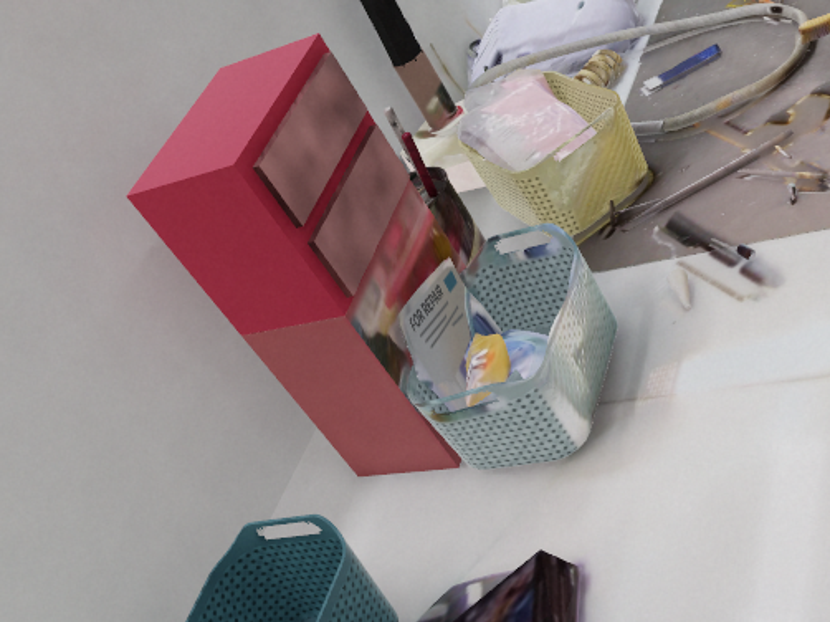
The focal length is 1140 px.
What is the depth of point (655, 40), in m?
1.145
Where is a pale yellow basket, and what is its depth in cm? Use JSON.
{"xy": [605, 174], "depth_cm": 92.7}
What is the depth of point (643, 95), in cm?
107.5
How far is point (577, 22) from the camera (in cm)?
114.5
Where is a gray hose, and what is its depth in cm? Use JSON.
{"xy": [769, 7], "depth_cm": 105.7}
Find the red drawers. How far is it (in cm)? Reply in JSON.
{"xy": [313, 194], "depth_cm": 70.2}
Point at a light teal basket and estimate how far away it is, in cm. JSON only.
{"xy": [493, 432], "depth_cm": 74.5}
